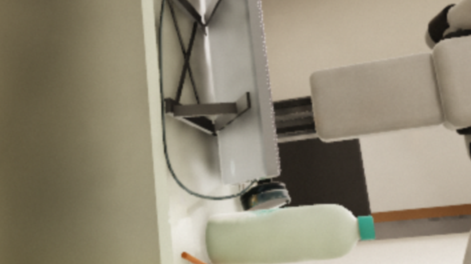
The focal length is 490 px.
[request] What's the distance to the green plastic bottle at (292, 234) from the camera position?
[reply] 60.1 centimeters
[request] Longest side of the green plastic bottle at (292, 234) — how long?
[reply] 19.3 centimeters
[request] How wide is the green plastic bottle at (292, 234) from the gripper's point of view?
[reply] 6.9 centimeters
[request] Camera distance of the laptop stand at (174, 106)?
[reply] 57.7 centimeters
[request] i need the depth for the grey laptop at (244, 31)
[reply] 56.0 centimeters
